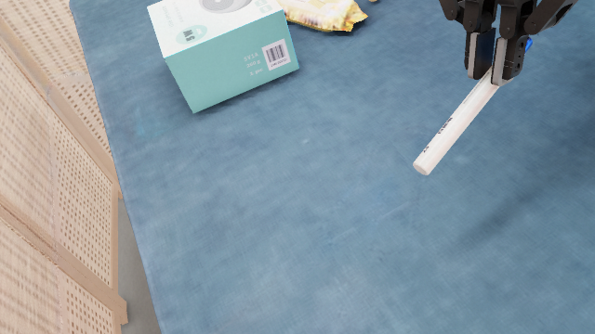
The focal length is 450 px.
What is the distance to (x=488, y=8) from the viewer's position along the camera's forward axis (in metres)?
0.345

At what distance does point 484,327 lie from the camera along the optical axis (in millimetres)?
352

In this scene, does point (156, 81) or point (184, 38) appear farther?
point (156, 81)

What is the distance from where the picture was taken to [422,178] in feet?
1.515

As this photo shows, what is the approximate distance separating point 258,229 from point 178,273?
0.091 meters

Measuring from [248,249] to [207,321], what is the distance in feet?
0.260

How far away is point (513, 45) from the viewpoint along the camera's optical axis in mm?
325

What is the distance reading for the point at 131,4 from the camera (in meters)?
0.917

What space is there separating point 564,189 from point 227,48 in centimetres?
41.3

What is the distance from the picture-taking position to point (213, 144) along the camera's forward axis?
57.0 centimetres

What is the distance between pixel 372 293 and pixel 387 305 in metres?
0.017

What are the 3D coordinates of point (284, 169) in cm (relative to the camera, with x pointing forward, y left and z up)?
(51.3, 1.4, -0.3)

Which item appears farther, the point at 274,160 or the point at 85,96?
the point at 85,96

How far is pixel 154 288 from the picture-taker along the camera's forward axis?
445 millimetres

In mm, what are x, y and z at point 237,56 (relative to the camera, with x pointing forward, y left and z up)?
(589, 79, 146)

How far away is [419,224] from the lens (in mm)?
427

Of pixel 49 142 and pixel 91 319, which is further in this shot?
pixel 49 142
